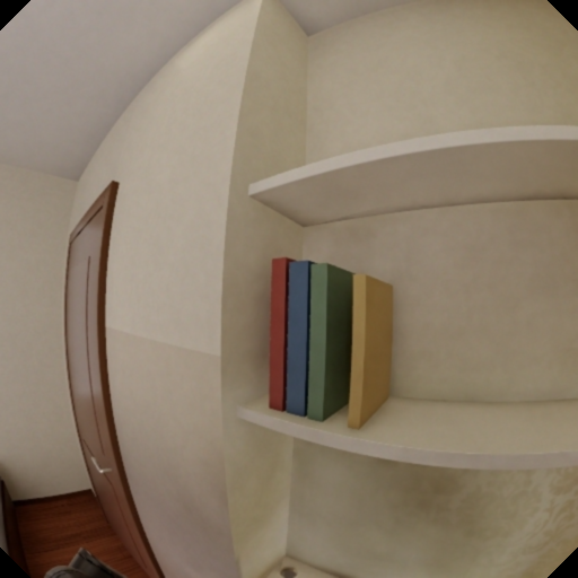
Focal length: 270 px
What's the z-distance of the book at (377,334) from the camera in mm? Tell me briefly.
Around 364 millimeters.

Distance of the point at (453,526) from the lens in mm? Tell me briefly.
I'd say 316 millimeters.

How far off is the book at (377,334) from the point at (279,402) in mm? Tell me briefly.
About 181 millimeters apart.

